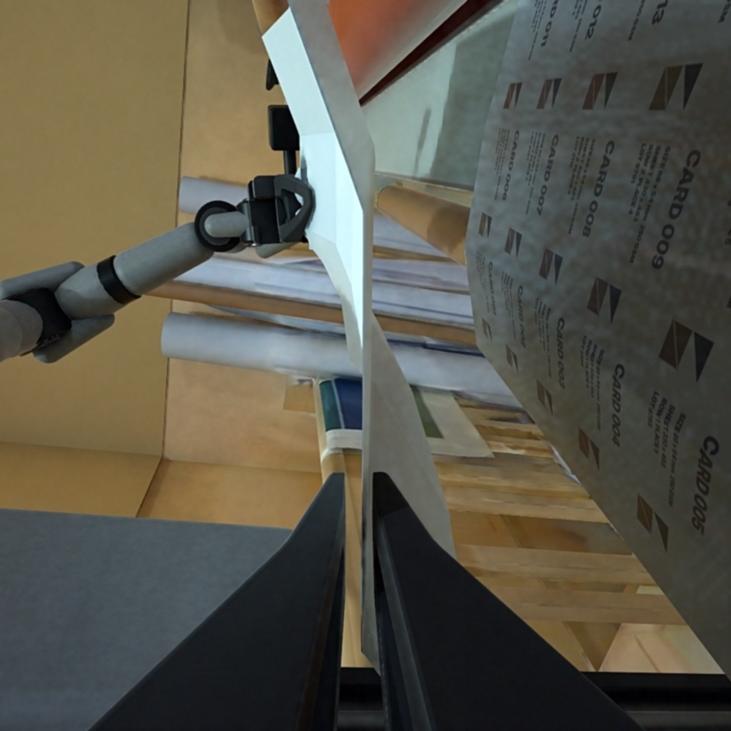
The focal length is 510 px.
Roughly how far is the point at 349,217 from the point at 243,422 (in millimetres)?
1750

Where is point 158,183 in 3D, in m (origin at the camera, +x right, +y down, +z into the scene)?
(-0.653, -0.574, 1.617)

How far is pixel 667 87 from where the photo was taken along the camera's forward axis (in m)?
0.207

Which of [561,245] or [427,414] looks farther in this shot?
[427,414]

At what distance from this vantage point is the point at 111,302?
2.219 ft

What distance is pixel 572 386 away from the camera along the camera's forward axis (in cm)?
28.3

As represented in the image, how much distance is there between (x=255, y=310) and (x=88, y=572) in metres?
1.285

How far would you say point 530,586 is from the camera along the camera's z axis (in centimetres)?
171.0

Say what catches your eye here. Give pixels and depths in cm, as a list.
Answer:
- tall white rolls [264,346]: 166.8 cm
- brown tube [268,305]: 156.3 cm

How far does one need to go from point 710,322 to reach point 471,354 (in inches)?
65.06

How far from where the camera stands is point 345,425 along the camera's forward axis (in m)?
1.427

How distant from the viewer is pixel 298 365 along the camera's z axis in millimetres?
1690

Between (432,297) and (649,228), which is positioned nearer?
(649,228)

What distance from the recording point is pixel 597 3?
10.42 inches

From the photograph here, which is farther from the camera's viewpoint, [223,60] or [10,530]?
[223,60]

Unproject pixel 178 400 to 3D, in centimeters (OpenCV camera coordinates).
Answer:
(-69.5, 13.2, 190.5)

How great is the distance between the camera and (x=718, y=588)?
0.636 feet

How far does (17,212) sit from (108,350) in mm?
502
